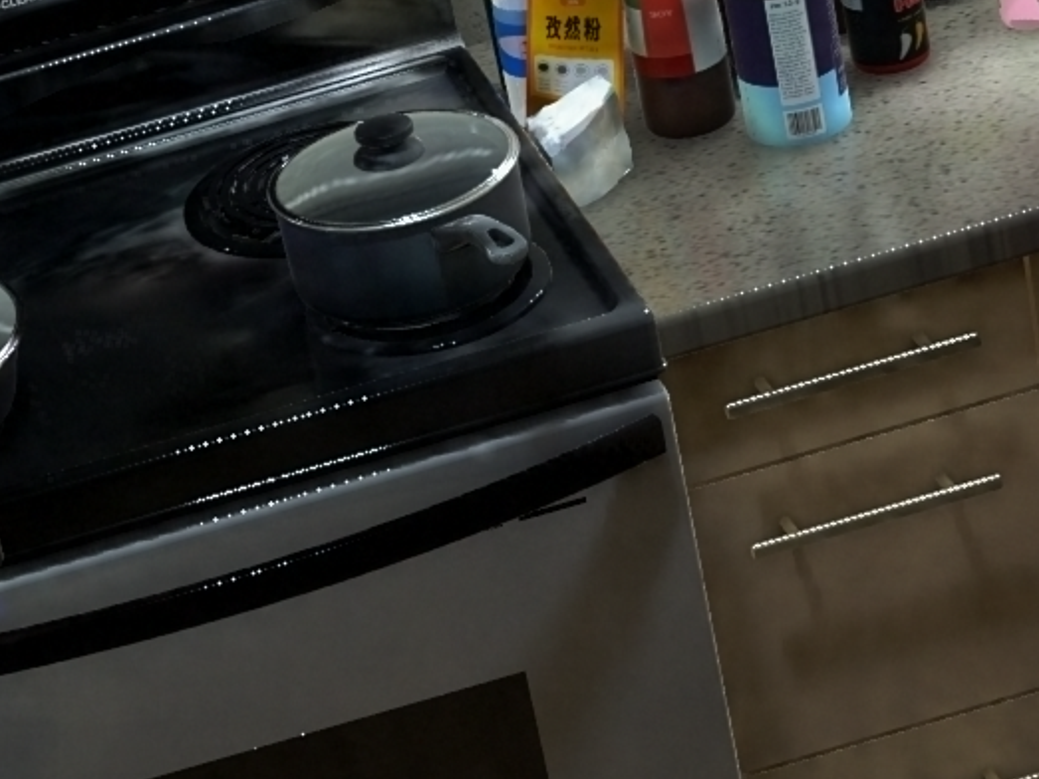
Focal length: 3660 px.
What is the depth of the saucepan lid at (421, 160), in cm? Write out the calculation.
Real size ≈ 18.9 cm
Opposite edges: (270, 198), (514, 137)
Size in pixels = √((514 - 270)² + (198 - 137)²) = 252 px
Distance from the camera = focal length · real size / size in pixels = 3660 · 18.9 / 252 = 274.5 cm
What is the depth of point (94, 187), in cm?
312.2
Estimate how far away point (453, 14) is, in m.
3.168
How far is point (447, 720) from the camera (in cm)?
277.8
